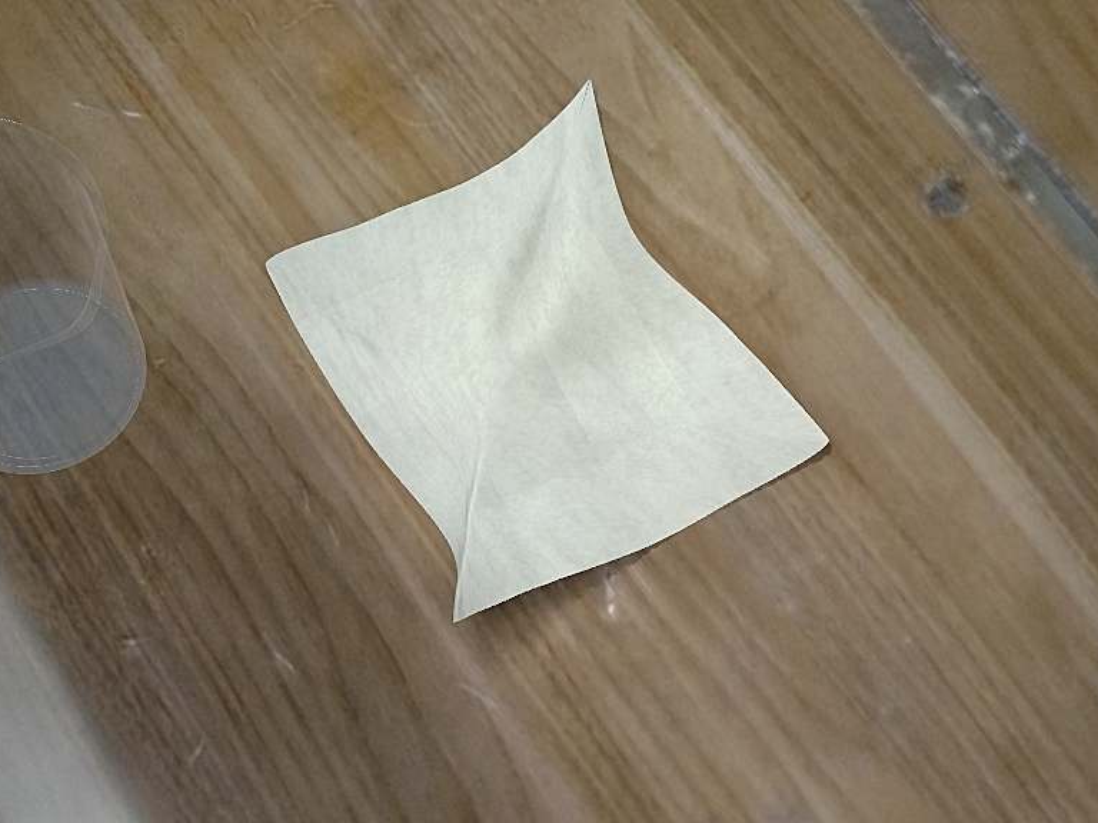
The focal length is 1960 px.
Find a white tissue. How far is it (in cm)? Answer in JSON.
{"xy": [531, 293], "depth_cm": 64.5}
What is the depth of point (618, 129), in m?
0.68
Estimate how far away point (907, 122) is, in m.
0.69
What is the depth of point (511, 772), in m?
0.59
